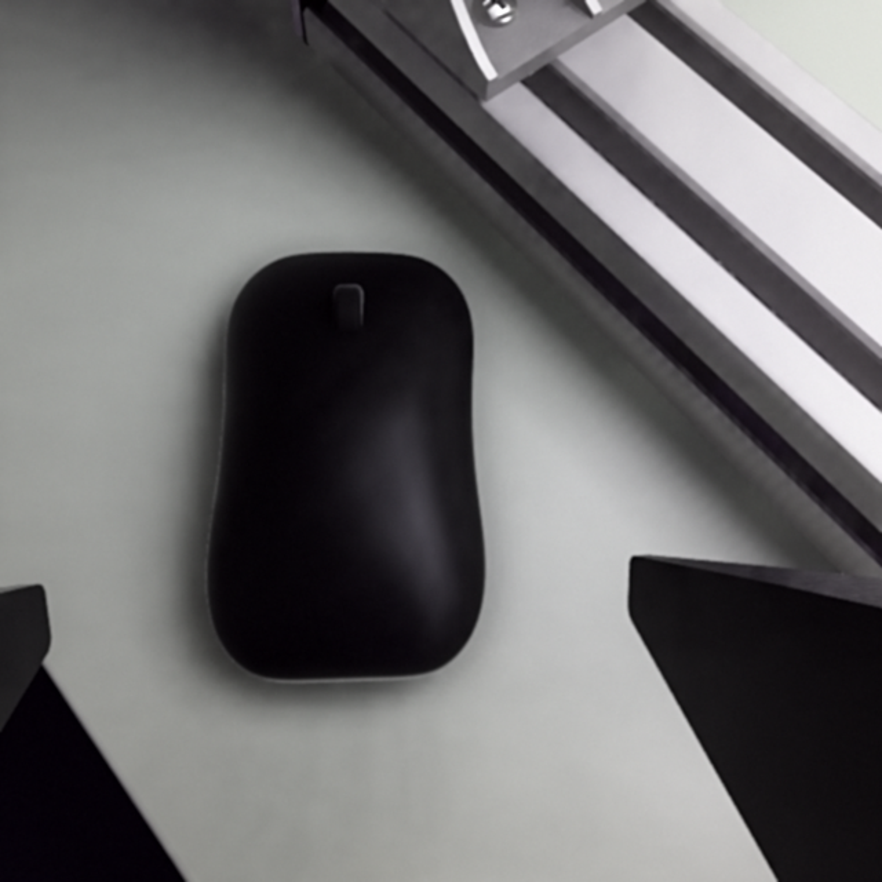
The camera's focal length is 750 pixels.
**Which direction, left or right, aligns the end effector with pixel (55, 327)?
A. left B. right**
A. left

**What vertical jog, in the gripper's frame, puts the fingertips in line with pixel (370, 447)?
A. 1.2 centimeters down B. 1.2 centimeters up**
B. 1.2 centimeters up

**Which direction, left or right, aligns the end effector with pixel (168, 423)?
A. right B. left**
B. left

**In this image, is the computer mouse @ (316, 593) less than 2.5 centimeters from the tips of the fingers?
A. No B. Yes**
A. No

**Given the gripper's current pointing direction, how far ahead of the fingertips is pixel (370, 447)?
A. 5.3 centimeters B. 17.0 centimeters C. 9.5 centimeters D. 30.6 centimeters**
A. 5.3 centimeters

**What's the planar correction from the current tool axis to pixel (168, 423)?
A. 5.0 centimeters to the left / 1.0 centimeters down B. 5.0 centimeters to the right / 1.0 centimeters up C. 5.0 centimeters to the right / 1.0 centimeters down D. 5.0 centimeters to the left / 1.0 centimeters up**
D. 5.0 centimeters to the left / 1.0 centimeters up

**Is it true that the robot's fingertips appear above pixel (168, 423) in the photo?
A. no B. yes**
A. no

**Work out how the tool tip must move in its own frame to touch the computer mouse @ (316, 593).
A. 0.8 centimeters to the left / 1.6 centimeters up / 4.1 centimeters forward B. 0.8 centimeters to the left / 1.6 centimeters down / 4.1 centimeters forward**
B. 0.8 centimeters to the left / 1.6 centimeters down / 4.1 centimeters forward

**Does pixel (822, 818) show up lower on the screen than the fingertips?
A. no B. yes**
B. yes

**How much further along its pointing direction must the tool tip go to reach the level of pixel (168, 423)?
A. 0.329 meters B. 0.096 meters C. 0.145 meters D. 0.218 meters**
B. 0.096 meters

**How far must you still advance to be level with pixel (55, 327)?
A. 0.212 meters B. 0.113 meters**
B. 0.113 meters

